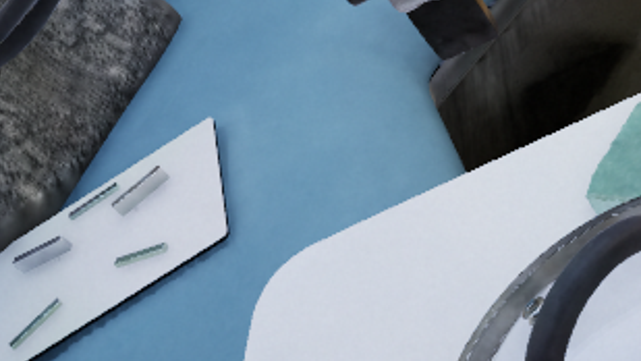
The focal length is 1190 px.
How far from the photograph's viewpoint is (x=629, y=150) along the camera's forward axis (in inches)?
22.53

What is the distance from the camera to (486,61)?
1.905 metres

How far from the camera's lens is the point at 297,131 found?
1162mm

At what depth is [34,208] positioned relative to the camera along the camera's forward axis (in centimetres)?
130.7

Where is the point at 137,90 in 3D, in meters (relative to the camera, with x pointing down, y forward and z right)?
(-0.106, 1.431, -0.210)

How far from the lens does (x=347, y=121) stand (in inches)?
44.71

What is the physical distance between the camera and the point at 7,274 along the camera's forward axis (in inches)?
49.71

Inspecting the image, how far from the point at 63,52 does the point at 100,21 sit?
0.059 m

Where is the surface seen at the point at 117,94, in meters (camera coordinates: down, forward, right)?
(-0.100, 1.405, -0.229)

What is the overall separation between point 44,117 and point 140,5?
201 mm

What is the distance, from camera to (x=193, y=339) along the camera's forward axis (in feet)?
3.350

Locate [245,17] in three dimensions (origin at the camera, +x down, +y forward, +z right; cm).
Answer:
(-18.9, 139.7, -8.5)

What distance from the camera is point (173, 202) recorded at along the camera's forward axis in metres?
1.175

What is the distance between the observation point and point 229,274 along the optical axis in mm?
1055
